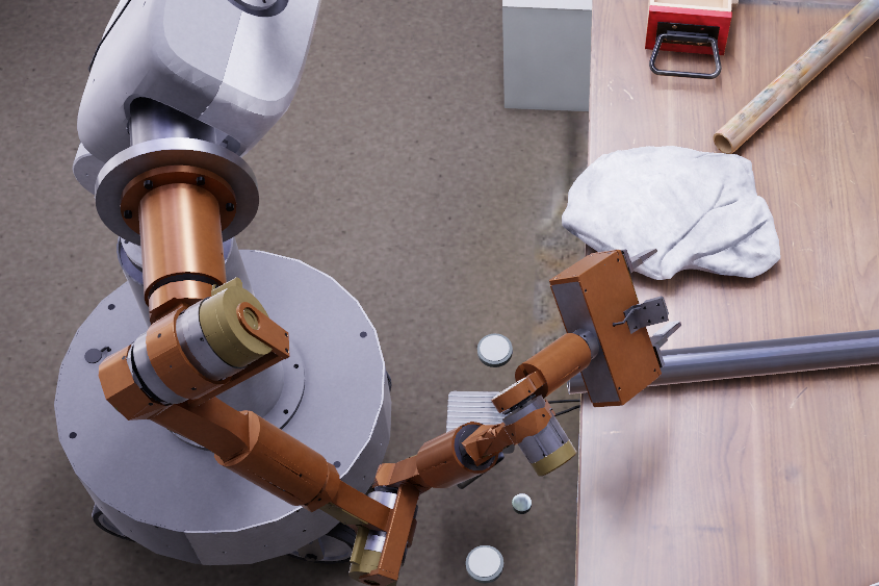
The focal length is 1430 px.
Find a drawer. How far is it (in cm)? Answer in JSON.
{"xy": [695, 20], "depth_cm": 198.7}
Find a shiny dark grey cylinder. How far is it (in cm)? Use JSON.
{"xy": [679, 359], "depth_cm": 177.4}
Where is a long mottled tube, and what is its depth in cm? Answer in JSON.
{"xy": [761, 111], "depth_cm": 197.1}
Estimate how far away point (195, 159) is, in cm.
145.8
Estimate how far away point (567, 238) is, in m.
2.950
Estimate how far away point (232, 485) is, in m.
2.304
